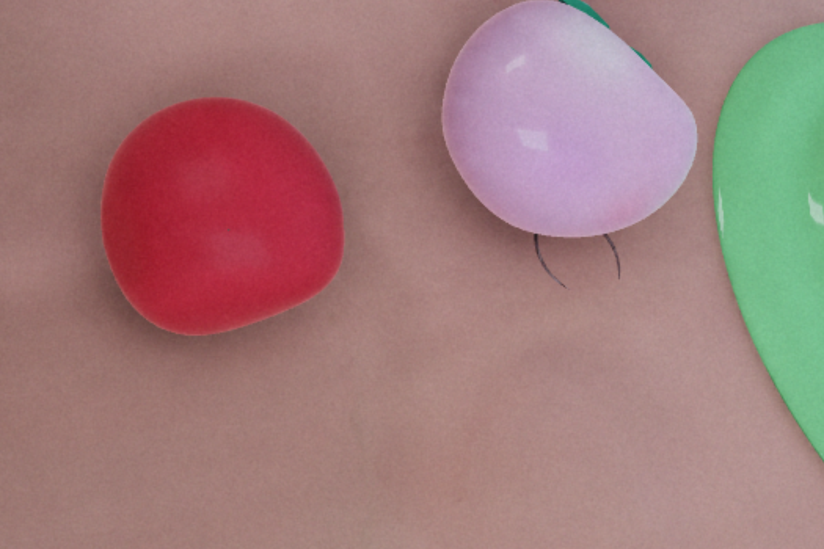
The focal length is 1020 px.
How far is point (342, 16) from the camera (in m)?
0.277
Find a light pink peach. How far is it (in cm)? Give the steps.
Location: (579, 163)
Edges: (473, 34), (645, 217)
Apparent size = sqrt((645 - 473)**2 + (217 - 34)**2) = 251 px
Actual size ~ 6.1 cm
Depth = focal length * actual size / apparent size = 1020 * 6.1 / 251 = 24.8 cm
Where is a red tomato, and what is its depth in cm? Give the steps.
Location: (262, 217)
Edges: (105, 249), (331, 174)
Apparent size = sqrt((331 - 105)**2 + (249 - 174)**2) = 238 px
Actual size ~ 5.0 cm
Depth = focal length * actual size / apparent size = 1020 * 5.0 / 238 = 21.4 cm
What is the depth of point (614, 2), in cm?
30.8
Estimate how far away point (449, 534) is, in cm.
24.5
